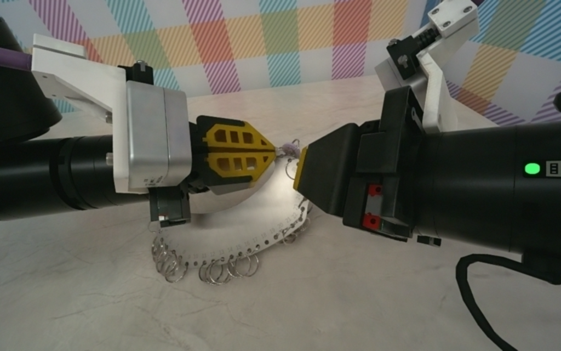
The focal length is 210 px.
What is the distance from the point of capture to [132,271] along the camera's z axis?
0.693ft

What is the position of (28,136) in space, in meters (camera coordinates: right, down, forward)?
(-0.160, -0.025, 0.131)

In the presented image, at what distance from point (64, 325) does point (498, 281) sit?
368 millimetres

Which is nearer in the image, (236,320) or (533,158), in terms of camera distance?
(533,158)

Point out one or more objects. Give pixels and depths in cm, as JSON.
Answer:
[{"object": "grey metal plate", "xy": [246, 224], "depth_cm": 20.2}]

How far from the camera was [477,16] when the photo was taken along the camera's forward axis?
0.347ft

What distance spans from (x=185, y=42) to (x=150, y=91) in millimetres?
567

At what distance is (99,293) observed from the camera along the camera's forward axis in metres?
0.198

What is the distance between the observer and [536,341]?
0.457ft

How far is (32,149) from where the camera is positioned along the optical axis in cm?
13.7

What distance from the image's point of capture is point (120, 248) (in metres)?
0.235

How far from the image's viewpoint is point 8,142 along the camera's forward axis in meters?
0.125

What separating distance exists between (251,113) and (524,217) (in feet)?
1.476

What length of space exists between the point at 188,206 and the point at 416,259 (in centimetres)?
20.2

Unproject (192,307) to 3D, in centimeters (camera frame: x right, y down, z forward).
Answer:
(-7.6, 11.4, 17.9)

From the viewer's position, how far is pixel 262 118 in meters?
0.442

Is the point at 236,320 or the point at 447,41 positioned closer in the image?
the point at 447,41

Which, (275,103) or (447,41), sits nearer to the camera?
(447,41)
